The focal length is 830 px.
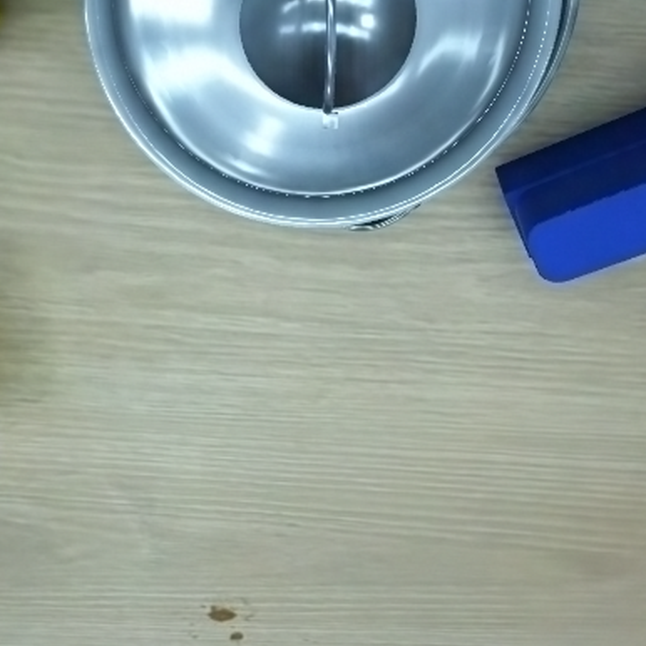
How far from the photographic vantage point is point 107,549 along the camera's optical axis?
1.489ft

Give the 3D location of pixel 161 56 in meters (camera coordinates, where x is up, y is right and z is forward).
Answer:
(0.069, -0.042, 0.211)

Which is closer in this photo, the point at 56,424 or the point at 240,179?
the point at 240,179

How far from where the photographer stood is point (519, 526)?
442 mm

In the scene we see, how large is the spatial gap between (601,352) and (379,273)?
0.107 m

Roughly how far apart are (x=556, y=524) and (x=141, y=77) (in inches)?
12.90

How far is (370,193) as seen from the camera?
0.243 meters

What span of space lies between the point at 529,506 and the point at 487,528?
2.6 centimetres

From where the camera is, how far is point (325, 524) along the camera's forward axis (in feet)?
1.444

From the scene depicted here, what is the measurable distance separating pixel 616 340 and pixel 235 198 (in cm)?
19.8

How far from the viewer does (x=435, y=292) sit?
0.339 metres

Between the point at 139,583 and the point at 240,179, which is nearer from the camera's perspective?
the point at 240,179

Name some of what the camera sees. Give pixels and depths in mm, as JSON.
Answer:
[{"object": "pot lid", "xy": [380, 47], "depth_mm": 213}]

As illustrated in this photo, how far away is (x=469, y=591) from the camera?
0.481m

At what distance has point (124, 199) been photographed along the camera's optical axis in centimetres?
30.9

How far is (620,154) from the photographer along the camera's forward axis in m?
0.275

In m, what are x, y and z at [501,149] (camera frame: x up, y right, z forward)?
(0.062, 0.064, 0.296)

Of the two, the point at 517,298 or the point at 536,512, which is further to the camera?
the point at 536,512
